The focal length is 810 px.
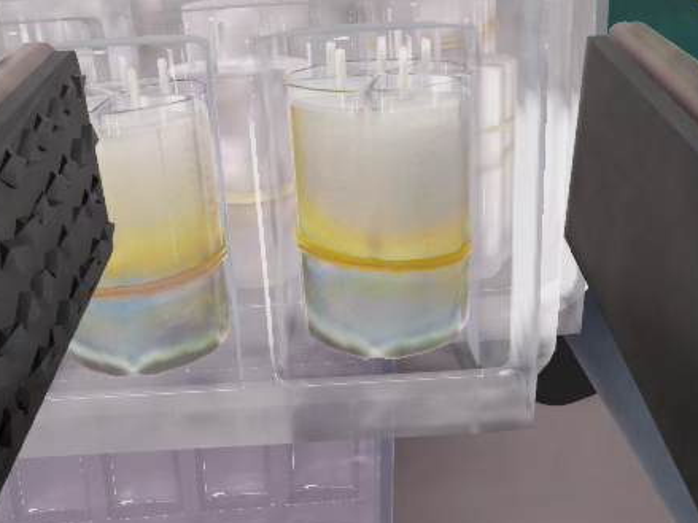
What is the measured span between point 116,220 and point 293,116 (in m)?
0.042

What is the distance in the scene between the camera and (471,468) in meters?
1.260

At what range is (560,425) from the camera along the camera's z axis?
1.235m

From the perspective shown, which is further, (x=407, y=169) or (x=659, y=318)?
(x=407, y=169)

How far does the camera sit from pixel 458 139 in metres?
0.165

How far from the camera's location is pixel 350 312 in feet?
0.569

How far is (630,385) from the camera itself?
712 mm

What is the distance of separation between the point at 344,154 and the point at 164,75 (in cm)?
4.5

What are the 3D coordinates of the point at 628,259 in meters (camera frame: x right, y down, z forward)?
(0.025, 0.000, 0.074)

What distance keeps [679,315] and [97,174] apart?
62mm

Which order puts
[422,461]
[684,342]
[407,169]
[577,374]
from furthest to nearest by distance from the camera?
[422,461] > [577,374] > [407,169] > [684,342]

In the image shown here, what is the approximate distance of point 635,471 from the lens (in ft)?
4.168

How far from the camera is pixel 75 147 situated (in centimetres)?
8.3

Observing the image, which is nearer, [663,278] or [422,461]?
[663,278]

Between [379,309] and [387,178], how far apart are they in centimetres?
2.9

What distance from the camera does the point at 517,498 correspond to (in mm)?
1284

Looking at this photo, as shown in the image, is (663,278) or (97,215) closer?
(663,278)

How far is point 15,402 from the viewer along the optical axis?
68 millimetres

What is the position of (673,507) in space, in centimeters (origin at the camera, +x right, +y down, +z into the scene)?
(24.5, 18.6, 62.8)

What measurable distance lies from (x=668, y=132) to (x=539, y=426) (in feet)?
4.025

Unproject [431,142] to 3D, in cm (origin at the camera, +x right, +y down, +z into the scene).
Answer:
(1.6, -2.4, 16.1)

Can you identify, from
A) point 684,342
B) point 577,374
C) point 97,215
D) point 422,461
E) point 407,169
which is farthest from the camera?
point 422,461

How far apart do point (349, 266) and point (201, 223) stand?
3.3 centimetres
